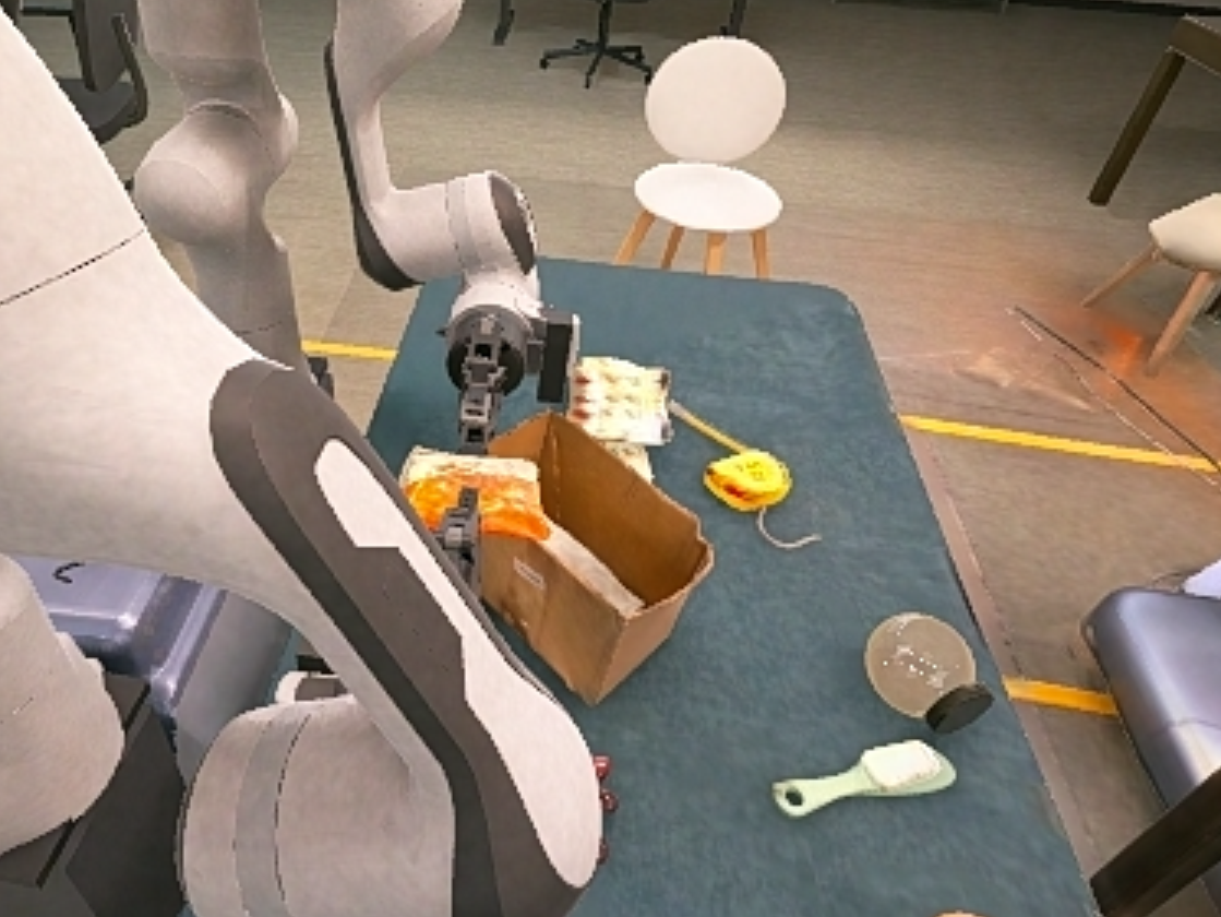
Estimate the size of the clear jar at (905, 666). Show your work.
True span ~ 9.2 cm
Opposite edges: (874, 688), (956, 632)
Span in pixels = sqrt((956 - 874)**2 + (688 - 632)**2) = 99 px
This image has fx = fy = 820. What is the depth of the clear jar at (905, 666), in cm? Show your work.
Depth = focal length * true span / span in pixels = 820 * 9.2 / 99 = 76.2 cm
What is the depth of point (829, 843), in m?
0.684
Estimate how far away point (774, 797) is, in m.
0.705
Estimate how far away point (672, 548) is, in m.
0.797
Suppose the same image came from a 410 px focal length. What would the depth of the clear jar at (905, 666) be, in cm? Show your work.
Depth = focal length * true span / span in pixels = 410 * 9.2 / 99 = 38.1 cm
